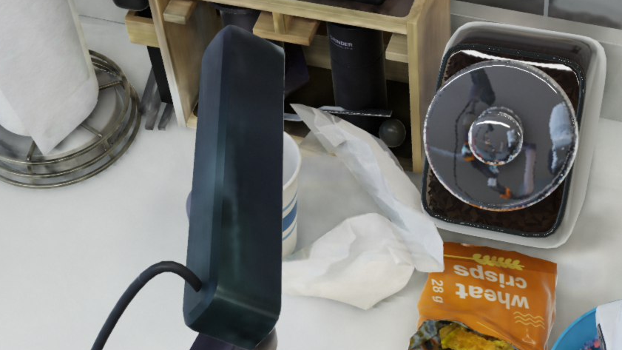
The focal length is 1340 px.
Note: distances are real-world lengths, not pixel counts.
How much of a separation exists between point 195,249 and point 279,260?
3.6 cm

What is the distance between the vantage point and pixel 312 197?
1267mm

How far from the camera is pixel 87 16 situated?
4.778ft

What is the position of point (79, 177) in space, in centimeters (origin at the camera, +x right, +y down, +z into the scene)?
(-22.5, 0.2, 130.1)

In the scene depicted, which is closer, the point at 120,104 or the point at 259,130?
the point at 259,130

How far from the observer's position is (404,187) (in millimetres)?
1183

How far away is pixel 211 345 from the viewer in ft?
2.16

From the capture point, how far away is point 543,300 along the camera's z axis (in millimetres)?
1093

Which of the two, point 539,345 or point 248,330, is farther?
point 539,345

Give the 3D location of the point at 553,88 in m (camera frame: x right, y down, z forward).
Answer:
(0.195, -0.070, 1.074)

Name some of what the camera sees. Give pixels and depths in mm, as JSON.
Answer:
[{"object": "paper towel holder", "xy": [14, 153], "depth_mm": 1301}, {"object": "blue bowl", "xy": [574, 337], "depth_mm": 1079}, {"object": "white napkin", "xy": [363, 277], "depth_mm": 1162}]

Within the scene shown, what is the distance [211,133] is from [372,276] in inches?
22.53

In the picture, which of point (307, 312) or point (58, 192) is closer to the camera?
point (307, 312)

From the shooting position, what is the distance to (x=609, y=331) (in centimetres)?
77.7

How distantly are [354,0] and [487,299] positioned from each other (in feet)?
0.92

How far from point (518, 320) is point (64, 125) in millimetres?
488

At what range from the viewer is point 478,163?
3.592ft

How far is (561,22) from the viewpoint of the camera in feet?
4.09
